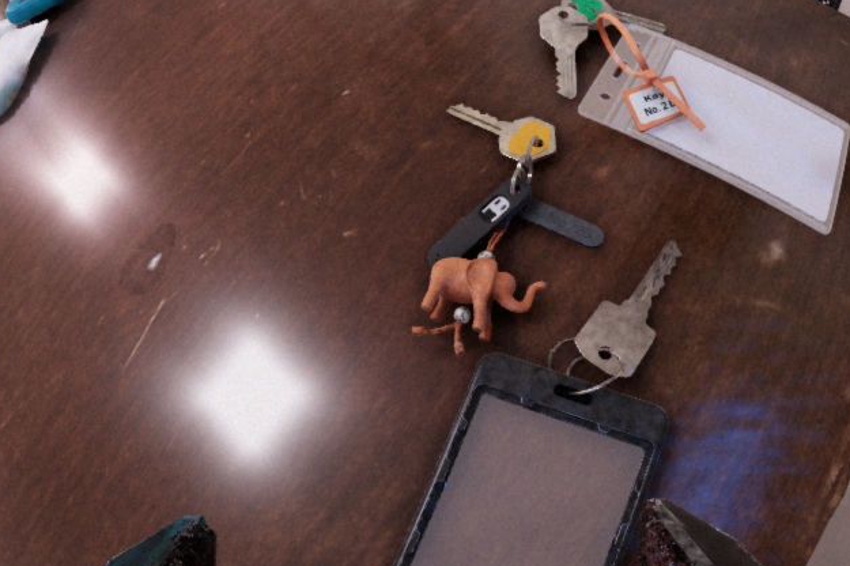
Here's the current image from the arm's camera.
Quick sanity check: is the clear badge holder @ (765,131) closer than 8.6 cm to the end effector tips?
No
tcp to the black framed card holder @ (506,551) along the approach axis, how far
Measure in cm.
4.5 cm
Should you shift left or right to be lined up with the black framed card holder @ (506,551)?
Right
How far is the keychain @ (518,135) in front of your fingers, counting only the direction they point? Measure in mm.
163 mm
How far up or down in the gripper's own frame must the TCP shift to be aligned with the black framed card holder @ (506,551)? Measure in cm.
Down by 6.8 cm
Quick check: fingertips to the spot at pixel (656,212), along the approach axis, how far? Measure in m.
0.129 m
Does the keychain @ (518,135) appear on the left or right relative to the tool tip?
Right
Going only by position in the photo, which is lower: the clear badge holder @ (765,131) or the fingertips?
The fingertips
